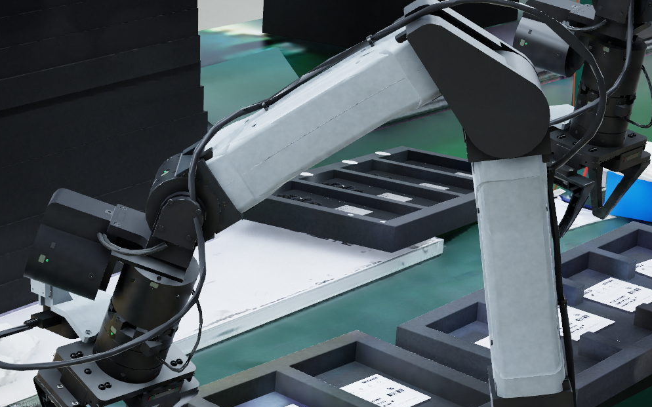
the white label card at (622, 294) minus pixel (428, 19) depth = 0.75 meters.
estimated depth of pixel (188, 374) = 1.51 meters.
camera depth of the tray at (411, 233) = 2.15 meters.
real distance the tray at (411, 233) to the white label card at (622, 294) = 0.25 meters.
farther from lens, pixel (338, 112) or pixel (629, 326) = Pixel (629, 326).
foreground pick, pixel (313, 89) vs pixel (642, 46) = Pixel (313, 89).
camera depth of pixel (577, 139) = 1.87 meters.
